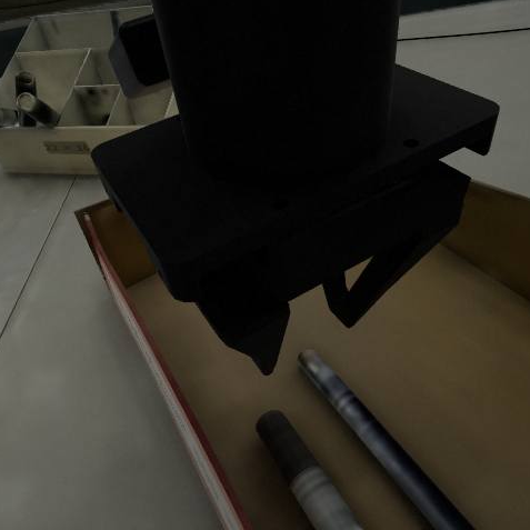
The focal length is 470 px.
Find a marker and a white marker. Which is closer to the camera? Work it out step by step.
Marker: pixel (36, 106), depth ≈ 42.4 cm
White marker: pixel (318, 493), depth ≈ 20.9 cm
Depths: 20.9 < 42.4
Closer to the camera: white marker
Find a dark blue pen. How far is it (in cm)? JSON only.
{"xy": [453, 519], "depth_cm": 19.9}
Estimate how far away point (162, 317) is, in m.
0.328
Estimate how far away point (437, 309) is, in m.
0.298
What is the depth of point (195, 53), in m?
0.098
